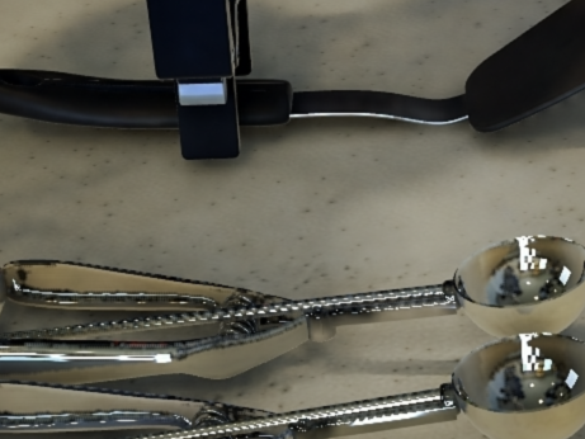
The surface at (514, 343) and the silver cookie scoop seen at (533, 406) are 1.9cm apart.
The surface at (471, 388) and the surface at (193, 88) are 19.5cm apart.
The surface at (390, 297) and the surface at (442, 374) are 3.2cm apart.
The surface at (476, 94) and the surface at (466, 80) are 3.0cm apart.
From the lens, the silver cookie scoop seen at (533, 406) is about 55.1cm away.
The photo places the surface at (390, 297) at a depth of 58.6cm.
